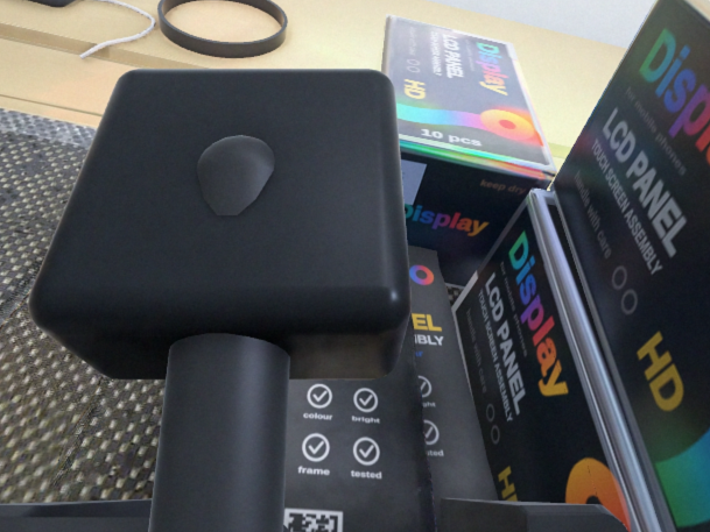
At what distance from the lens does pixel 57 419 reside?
8.64 inches

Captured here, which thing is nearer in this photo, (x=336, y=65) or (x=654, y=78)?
(x=654, y=78)

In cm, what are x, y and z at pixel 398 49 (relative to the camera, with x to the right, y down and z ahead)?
(2.9, -14.9, 31.9)

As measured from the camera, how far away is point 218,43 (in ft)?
1.500

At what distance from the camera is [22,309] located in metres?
0.250

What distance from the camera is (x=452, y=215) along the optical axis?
0.277 metres

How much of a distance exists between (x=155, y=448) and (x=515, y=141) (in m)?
0.240

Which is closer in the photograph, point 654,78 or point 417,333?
point 654,78

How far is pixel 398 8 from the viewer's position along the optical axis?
2.167 ft

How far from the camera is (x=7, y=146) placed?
0.324 metres

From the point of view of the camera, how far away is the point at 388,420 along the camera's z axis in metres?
0.207

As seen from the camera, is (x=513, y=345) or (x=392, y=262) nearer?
(x=392, y=262)

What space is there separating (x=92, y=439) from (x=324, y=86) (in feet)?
0.705

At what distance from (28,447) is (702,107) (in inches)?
11.22

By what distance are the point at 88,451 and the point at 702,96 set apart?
269 mm

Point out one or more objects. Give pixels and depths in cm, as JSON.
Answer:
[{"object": "black band", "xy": [208, 50], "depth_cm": 46.2}]

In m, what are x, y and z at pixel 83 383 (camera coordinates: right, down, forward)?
(-0.131, 0.056, 0.232)

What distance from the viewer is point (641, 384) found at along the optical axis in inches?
6.08
